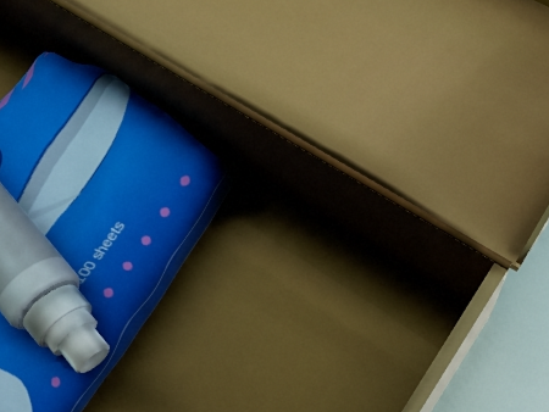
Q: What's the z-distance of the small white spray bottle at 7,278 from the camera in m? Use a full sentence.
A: In this image, the depth of the small white spray bottle at 7,278 is roughly 0.282 m.
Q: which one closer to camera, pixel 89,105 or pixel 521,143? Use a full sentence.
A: From the camera's viewpoint, the closer of pixel 89,105 and pixel 521,143 is pixel 521,143.
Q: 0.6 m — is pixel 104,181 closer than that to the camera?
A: yes
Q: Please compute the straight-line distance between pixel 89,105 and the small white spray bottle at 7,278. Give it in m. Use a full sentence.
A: The direct distance between pixel 89,105 and the small white spray bottle at 7,278 works out to 0.078 m.
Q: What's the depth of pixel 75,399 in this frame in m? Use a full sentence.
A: The range from the camera to pixel 75,399 is 0.305 m.
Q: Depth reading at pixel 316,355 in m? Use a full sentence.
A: The camera sees pixel 316,355 at a depth of 0.320 m.
